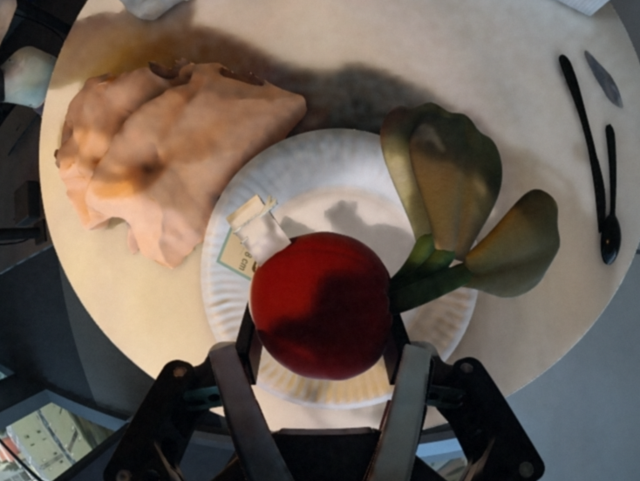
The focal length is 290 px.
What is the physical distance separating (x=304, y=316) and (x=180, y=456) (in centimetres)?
7.6

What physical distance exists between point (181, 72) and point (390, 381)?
26.9 cm

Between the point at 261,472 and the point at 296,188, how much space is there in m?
0.204

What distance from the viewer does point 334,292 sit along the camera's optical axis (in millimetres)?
108

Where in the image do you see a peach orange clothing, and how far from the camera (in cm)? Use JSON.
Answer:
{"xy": [166, 154], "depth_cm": 20.4}

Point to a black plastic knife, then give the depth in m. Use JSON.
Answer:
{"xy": [575, 86], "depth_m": 0.186}

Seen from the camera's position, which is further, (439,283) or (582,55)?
(582,55)

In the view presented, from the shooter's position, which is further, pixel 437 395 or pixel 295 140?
pixel 295 140

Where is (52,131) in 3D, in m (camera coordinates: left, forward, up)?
(0.408, 0.288, 0.170)

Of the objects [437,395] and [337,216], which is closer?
[437,395]

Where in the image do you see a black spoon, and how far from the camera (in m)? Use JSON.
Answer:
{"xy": [610, 224], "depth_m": 0.186}

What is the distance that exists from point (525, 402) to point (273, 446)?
1.420 metres

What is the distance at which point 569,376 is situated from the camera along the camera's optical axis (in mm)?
638

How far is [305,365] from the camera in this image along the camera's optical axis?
11.2 cm

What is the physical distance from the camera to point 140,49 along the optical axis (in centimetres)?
25.8

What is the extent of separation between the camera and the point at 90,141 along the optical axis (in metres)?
0.214

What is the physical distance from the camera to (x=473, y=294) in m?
0.202

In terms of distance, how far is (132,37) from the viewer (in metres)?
0.260

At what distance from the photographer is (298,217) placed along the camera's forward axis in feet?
0.774

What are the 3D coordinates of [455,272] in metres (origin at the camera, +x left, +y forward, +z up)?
(-0.061, 0.120, -0.014)

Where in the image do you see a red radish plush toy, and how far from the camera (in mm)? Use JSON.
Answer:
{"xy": [333, 295], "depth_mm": 107}
